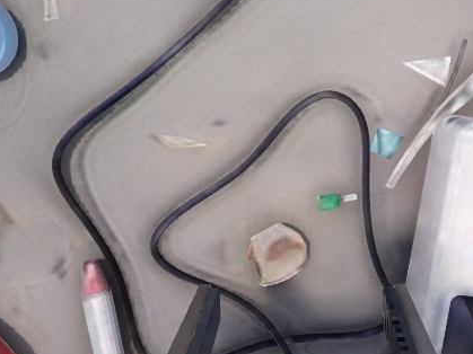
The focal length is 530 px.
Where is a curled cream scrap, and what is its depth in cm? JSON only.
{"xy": [285, 258], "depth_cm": 21.9}
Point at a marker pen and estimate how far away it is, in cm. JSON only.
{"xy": [104, 316], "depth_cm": 21.8}
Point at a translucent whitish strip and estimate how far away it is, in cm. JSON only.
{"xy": [440, 111], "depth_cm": 21.9}
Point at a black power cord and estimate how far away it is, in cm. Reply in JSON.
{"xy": [237, 171], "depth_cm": 22.0}
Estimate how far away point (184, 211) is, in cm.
22.2
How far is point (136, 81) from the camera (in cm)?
21.3
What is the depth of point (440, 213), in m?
0.200
